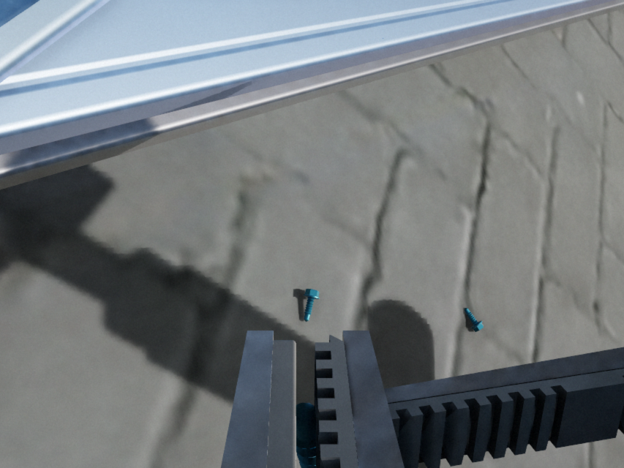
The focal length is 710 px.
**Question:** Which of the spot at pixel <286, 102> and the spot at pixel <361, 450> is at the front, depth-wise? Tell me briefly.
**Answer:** The spot at pixel <361, 450>, I think.

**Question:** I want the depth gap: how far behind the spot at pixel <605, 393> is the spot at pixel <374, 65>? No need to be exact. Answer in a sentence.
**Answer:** The gap is 37 centimeters.

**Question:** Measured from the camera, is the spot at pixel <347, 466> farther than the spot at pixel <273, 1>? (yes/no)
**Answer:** no

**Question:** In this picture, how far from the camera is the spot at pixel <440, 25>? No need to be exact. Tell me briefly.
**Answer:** Roughly 43 centimeters.

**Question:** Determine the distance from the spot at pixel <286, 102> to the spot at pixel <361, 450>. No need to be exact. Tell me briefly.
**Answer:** About 39 centimeters apart.

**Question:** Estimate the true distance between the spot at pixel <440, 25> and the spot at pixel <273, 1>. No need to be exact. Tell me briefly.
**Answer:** Straight line: 14 centimeters.

